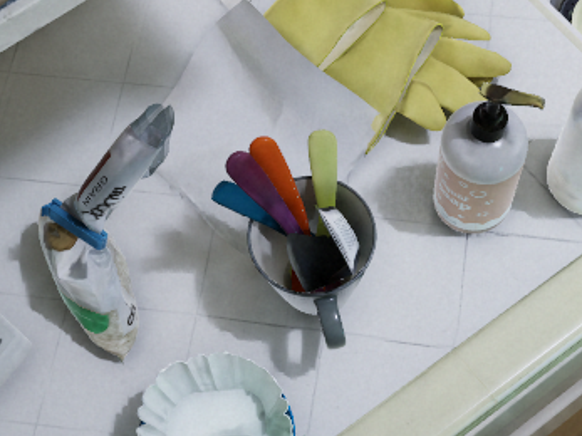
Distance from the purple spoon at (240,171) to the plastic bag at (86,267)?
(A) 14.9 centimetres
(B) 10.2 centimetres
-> A
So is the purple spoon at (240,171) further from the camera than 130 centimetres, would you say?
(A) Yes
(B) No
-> B
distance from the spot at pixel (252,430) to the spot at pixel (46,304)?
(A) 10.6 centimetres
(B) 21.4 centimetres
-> B
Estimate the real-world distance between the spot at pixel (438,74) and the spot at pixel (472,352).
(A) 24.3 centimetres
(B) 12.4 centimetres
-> A
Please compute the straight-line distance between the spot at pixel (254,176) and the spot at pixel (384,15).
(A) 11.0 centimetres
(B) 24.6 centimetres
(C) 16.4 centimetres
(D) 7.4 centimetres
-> B
